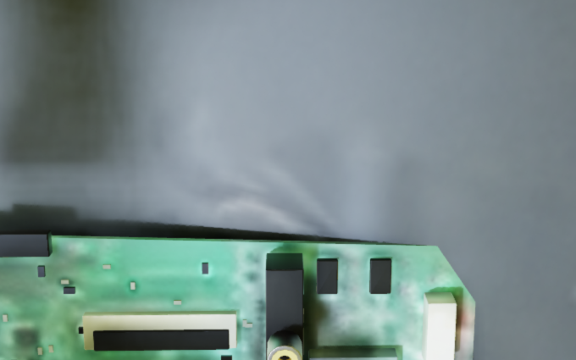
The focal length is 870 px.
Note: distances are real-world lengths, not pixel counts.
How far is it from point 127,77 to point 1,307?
6.5 cm

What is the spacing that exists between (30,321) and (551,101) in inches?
5.32

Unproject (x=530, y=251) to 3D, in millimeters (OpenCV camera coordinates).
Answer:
(58, 17, 207)

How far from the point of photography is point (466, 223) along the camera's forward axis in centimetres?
20.7

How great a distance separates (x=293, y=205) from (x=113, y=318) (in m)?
0.05

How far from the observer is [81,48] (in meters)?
0.20

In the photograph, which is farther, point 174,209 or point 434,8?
point 174,209

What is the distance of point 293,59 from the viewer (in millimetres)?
198

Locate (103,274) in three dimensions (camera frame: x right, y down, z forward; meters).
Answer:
(-0.045, 0.023, 0.211)

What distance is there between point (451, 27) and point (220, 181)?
66 millimetres

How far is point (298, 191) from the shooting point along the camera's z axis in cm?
20.9

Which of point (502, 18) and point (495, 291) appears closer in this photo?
point (502, 18)

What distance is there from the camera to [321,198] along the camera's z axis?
0.685 ft

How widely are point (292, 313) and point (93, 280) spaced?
0.163 ft

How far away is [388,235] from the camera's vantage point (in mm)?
210

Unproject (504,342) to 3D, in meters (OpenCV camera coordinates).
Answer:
(0.054, 0.041, 0.217)

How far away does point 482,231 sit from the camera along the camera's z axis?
0.21 meters

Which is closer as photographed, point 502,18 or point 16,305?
point 502,18

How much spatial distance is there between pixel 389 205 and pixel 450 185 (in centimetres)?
1.5

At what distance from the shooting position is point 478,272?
0.692 feet

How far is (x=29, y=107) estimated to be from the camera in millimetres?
209
